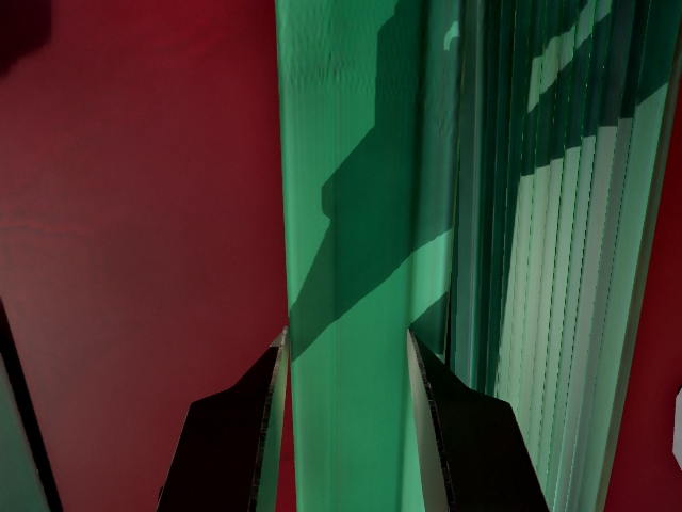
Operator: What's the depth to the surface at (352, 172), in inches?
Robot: 4.8 in
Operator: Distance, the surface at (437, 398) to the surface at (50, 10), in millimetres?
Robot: 101 mm
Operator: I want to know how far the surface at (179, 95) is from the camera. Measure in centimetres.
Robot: 14.2 cm
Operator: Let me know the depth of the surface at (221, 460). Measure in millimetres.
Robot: 90 mm
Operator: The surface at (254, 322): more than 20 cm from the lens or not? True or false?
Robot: false
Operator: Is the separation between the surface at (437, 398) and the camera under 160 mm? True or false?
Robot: true
